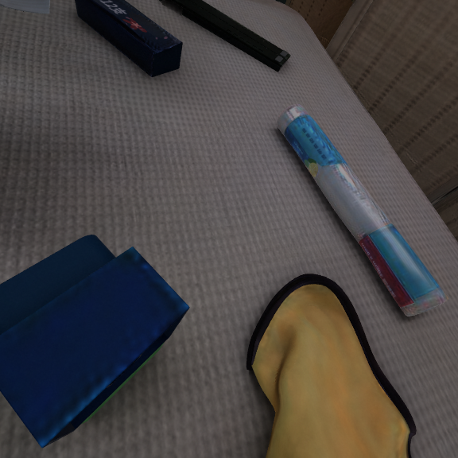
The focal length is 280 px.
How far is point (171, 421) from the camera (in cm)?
20.1
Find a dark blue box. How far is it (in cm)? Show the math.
Location: (124, 35)
Endpoints: (116, 48), (142, 13)
Size in the image = sqrt((142 - 116)^2 + (48 - 13)^2) = 44 px
Physical size ≈ 6.4 cm
Distance from the camera = focal length * physical size / size in the image = 280 * 6.4 / 44 = 40.7 cm
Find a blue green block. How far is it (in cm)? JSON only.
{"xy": [52, 375], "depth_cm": 9.3}
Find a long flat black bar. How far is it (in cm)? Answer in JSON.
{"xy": [217, 18], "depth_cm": 53.3}
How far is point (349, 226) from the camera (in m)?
0.346
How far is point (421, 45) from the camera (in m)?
0.603
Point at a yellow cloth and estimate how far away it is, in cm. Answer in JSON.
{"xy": [316, 385], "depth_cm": 20.6}
